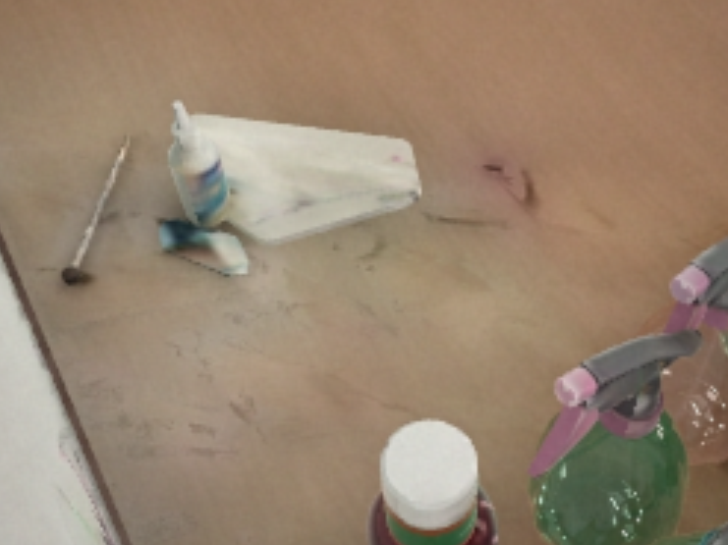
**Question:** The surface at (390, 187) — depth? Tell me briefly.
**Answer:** 760 mm.

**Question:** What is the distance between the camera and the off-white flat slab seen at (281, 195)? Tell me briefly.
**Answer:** Maybe 763 mm.

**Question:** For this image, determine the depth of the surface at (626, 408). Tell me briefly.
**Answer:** 494 mm, roughly.

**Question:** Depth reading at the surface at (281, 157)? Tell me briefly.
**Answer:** 785 mm, roughly.

